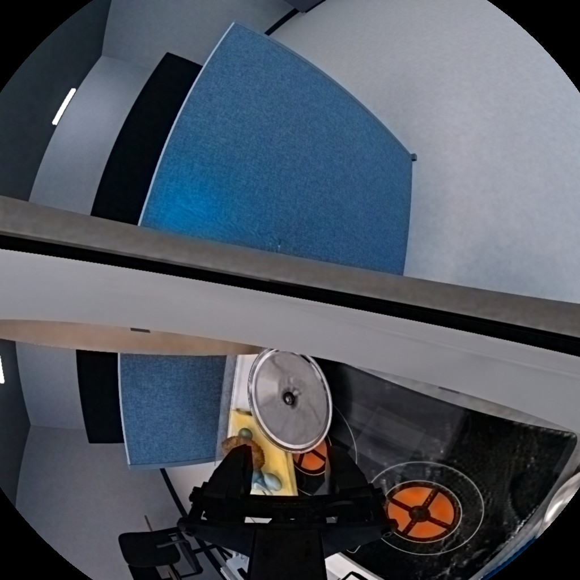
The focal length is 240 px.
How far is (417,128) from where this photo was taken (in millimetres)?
774

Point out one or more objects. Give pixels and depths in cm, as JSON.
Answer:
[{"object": "silver pot lid", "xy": [290, 382], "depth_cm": 19.1}]

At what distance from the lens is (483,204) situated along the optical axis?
58.8 cm

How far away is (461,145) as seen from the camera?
63.4 centimetres

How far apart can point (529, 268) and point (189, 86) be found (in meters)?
0.994

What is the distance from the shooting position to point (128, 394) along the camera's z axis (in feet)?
1.066

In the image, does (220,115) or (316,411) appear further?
(220,115)

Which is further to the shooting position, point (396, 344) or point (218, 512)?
point (218, 512)

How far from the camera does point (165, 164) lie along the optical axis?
32.1 cm

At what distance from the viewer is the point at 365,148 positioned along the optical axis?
60.6 centimetres

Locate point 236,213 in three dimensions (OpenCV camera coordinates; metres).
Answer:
(-0.096, -0.137, 0.412)

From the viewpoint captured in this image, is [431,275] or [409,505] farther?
[431,275]

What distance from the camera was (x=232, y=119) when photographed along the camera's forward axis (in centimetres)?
37.2

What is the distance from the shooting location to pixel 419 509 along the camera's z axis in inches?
3.79

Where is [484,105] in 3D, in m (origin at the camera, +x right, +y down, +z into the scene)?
(0.771, -0.730, 0.529)

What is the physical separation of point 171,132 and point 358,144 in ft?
1.656

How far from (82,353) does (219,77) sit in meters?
0.576

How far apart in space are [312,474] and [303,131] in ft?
1.985
